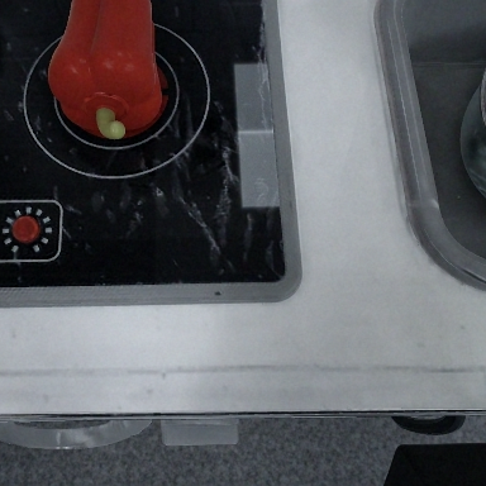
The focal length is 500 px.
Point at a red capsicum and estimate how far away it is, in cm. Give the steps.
Location: (99, 84)
Edge pixels: (48, 69), (156, 69)
Span in the image = 156 − 48 = 108 px
Real span ≈ 4.4 cm
Distance = focal length × real span ÷ span in the image = 500 × 4.4 ÷ 108 = 20.4 cm
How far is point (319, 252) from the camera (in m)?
0.222
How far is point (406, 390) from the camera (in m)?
0.204
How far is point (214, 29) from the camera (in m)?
0.256
